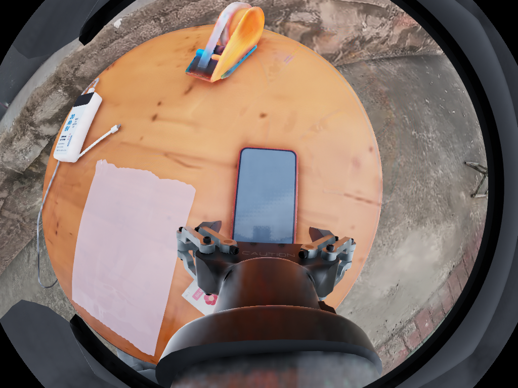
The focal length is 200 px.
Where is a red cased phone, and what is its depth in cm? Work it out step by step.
Pixel: (253, 220)
Edges: (234, 193), (297, 196)
Apparent size = √((297 − 234)² + (196 − 193)²) = 63 px
True size ≈ 7.7 cm
Distance from the camera = focal length × true size / apparent size = 200 × 7.7 / 63 = 24.4 cm
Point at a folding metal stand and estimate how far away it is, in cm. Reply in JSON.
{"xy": [468, 164], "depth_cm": 80.6}
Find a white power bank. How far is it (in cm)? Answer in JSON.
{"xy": [70, 135], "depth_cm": 24.6}
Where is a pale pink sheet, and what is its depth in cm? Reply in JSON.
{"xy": [144, 259], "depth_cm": 23.0}
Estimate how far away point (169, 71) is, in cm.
30.3
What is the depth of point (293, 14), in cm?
57.6
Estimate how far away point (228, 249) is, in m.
0.117
